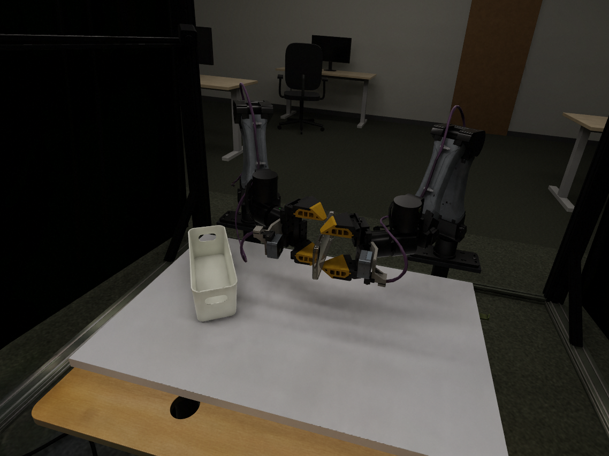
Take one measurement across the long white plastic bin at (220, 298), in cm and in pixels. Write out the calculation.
Real span ≈ 9.5 cm
Opposite edges: (190, 276), (234, 267)
Span in the image = √((234 − 190)² + (276 − 267)²) = 45 px
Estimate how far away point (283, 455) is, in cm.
58.7
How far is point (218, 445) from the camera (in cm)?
59.4
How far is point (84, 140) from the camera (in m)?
1.510
